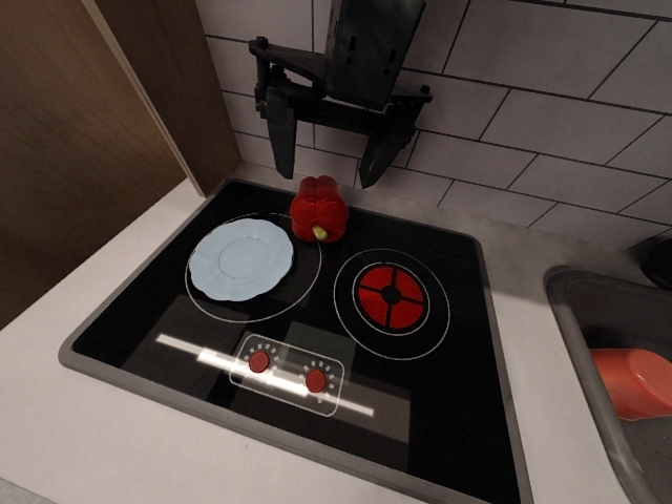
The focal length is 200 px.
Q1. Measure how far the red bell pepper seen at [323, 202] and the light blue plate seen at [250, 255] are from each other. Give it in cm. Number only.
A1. 7.6

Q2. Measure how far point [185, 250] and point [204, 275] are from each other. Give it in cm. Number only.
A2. 3.8

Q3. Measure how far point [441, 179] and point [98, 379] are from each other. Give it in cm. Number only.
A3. 30.1

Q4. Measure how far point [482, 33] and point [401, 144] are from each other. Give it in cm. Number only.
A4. 8.7

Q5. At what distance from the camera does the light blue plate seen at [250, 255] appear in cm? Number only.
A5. 16.9

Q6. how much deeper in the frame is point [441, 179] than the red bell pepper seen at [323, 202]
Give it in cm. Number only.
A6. 5.7

